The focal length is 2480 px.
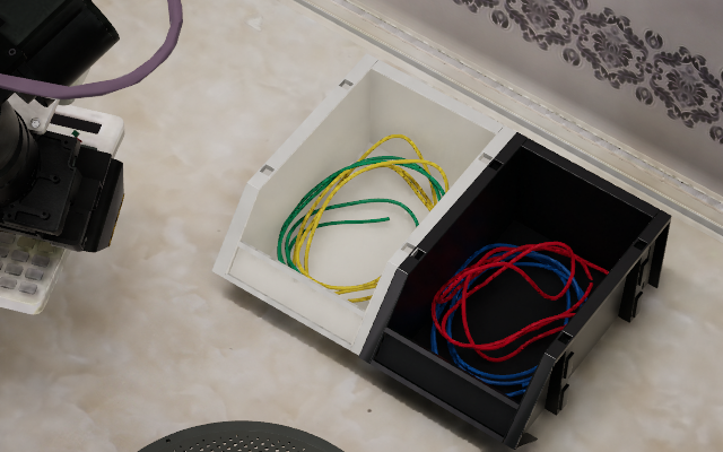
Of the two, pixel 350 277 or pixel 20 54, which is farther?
pixel 350 277

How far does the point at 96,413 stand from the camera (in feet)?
5.250

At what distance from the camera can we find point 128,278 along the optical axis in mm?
1666

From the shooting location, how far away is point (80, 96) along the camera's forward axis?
51.34 inches

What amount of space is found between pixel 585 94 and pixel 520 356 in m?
0.227

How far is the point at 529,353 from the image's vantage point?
5.349 ft

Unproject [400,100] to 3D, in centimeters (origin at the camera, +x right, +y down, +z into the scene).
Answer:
(2.6, -8.6, 168.4)

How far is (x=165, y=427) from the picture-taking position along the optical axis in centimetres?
159.4

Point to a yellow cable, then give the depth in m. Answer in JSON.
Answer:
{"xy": [424, 162], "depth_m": 1.676}

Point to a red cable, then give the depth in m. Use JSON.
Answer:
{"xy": [499, 345], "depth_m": 1.607}

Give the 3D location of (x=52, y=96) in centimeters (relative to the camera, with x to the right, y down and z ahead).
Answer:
(-16.1, -6.8, 129.5)

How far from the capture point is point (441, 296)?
1.611m

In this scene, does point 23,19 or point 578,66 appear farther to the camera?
point 578,66

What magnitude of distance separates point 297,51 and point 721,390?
0.405 meters

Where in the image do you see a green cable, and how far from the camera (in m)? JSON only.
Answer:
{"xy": [324, 185], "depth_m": 1.686}

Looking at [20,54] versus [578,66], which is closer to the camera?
[20,54]

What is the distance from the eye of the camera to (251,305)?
165.4 cm

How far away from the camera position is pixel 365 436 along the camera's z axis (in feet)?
5.224

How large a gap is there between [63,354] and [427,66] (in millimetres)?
364

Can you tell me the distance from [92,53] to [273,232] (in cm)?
30.0
